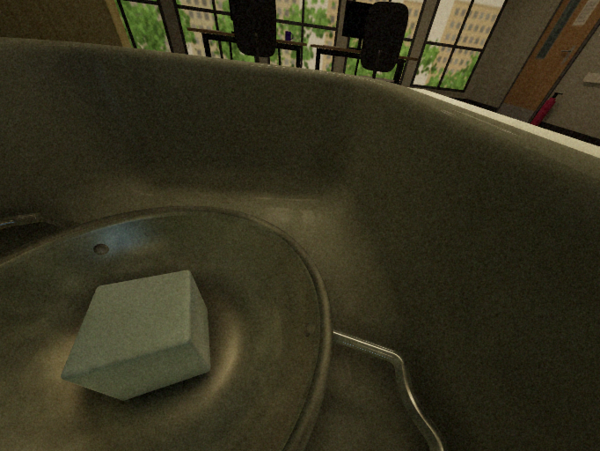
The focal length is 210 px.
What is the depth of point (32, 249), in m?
0.06
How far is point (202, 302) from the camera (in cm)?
7.6
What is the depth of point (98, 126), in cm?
11.4
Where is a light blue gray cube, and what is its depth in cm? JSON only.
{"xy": [142, 341], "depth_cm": 5.0}
